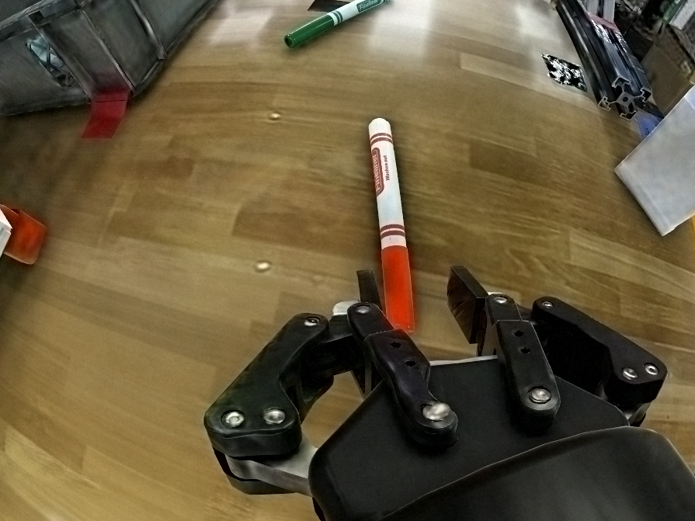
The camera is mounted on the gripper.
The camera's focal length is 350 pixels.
Still short of the white marker at (357, 5) after the jaws advance 50 centimeters straight ahead?
(a) No
(b) Yes
a

How far forward, along the gripper's axis, is the red tape at (106, 125) from the tips of the jaws?
(a) 12.5 centimeters
(b) 3.0 centimeters
(c) 6.1 centimeters
(d) 25.7 centimeters
a

Tool tip moves 14 centimeters along its heading. Still short of the spot at (284, 177) afterwards?
(a) No
(b) Yes
a

Report the distance the spot at (692, 255) lies ahead of the fingertips along the gripper's heading.
(a) 2.9 centimeters
(b) 1.4 centimeters
a

